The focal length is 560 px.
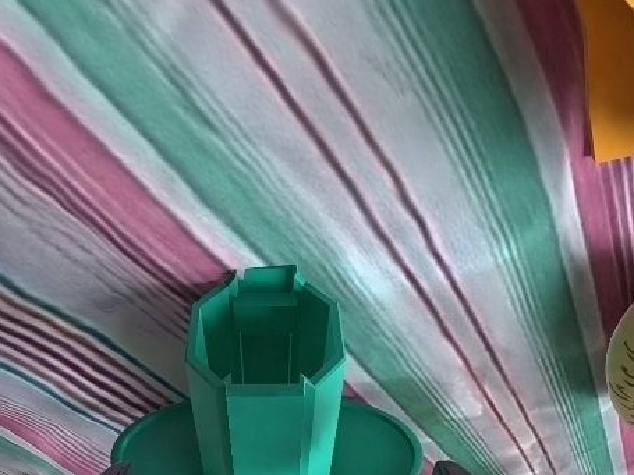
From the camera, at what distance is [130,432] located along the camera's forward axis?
0.138 meters

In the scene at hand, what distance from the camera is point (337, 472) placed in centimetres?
13.6

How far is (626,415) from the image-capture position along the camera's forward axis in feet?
0.459

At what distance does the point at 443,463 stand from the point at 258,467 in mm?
38

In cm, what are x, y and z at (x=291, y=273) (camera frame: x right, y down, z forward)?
(-0.5, 0.8, 11.7)

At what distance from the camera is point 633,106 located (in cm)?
9.2

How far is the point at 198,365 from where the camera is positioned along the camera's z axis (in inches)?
3.86

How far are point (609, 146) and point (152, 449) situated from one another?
0.426 ft

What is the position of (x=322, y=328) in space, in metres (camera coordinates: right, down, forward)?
(0.001, 0.019, 0.117)

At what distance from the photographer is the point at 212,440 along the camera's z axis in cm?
10.9

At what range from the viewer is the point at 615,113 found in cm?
9.3

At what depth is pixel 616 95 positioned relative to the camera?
0.298 ft
